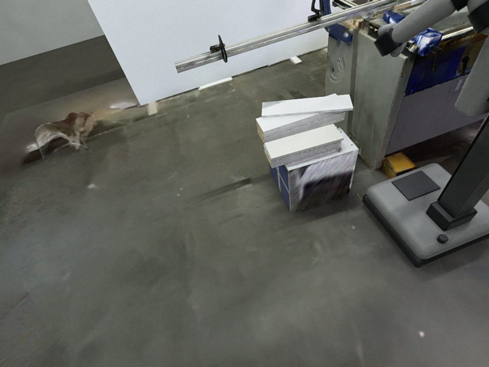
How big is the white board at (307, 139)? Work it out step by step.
Real size ≈ 40.2 cm
Opposite edges: (267, 151), (338, 131)
Size in the image = √((338 - 267)² + (151 - 131)²) = 74 px
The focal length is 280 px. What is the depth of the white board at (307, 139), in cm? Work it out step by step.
Distance = focal length · real size / size in the image = 280 · 40.2 / 74 = 152.1 cm
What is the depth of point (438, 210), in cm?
137.7
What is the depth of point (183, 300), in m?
1.556
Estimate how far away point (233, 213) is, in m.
1.882
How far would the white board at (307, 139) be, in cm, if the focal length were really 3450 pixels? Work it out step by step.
Distance = focal length · real size / size in the image = 3450 · 40.2 / 74 = 1874.2 cm
